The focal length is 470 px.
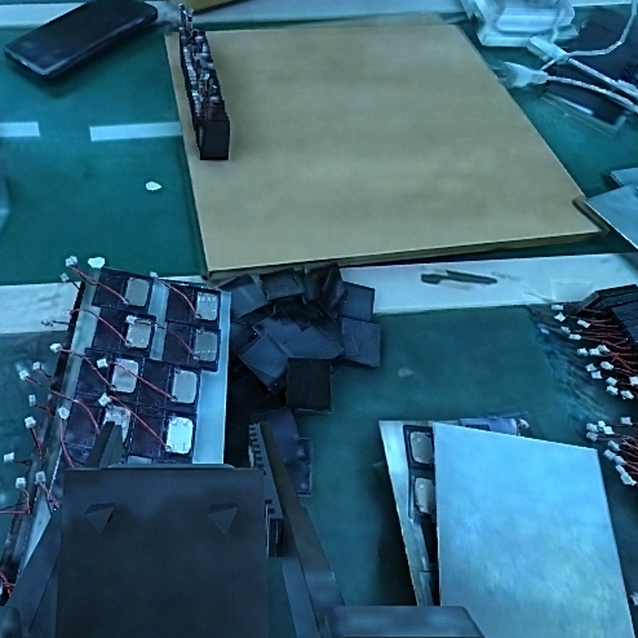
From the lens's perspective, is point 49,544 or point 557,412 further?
point 557,412

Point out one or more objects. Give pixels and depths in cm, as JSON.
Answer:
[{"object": "brown cardboard sheet", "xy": [388, 113], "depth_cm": 44.7}, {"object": "black phone", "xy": [76, 32], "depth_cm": 42.0}]

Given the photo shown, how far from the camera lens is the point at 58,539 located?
4.05 inches

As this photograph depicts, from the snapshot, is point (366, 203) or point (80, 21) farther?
point (80, 21)

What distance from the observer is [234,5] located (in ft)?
1.686

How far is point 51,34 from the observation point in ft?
1.350

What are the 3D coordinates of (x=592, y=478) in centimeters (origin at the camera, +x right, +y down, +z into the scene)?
(12.4, 7.7, 28.7)

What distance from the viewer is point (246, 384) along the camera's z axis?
285 mm

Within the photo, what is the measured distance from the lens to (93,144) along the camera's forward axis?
0.367 m

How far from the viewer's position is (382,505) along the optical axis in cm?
28.9

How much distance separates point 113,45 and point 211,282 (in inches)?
12.51

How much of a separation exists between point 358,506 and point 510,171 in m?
0.305

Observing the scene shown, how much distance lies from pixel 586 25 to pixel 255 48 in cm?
37.2

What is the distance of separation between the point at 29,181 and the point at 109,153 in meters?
0.073

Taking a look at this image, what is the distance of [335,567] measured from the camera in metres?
0.266

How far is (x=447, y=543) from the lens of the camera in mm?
259

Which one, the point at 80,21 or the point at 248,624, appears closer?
the point at 248,624

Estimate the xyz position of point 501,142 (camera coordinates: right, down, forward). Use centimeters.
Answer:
(14.1, -15.7, 45.5)
